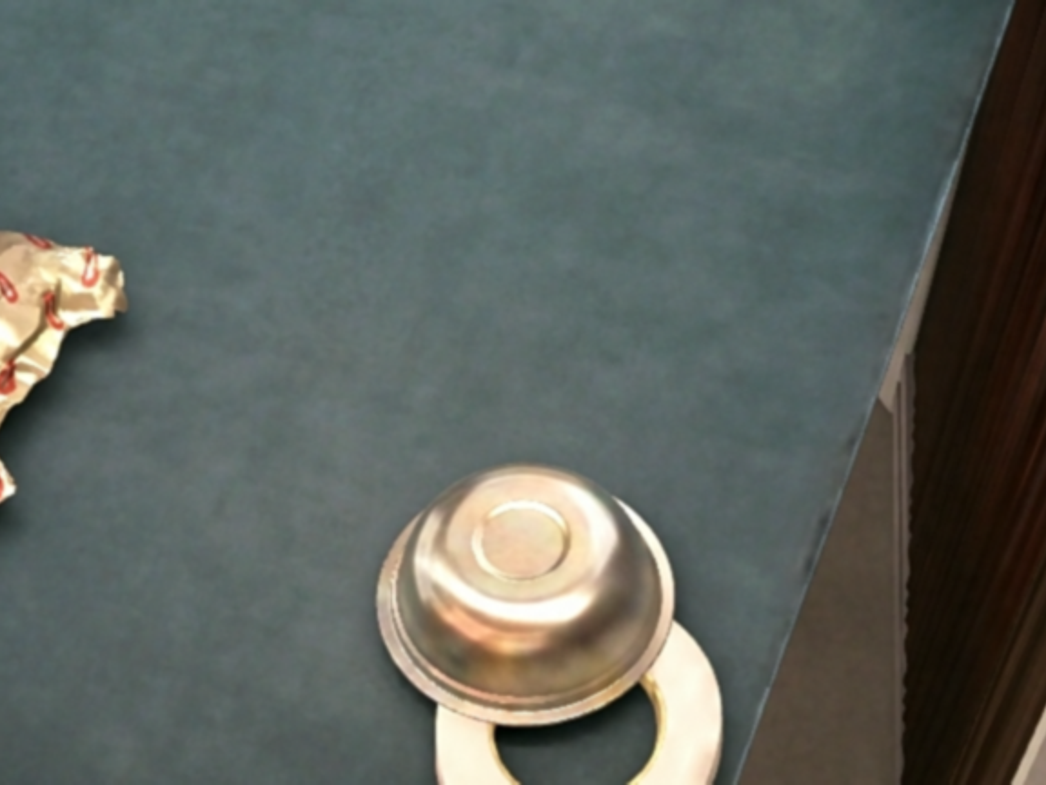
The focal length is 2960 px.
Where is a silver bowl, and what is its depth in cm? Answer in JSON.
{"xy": [545, 616], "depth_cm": 125.1}
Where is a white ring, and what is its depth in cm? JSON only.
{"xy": [671, 687], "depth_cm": 127.9}
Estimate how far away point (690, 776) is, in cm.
125.8
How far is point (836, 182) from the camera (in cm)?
142.3
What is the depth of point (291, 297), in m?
1.399
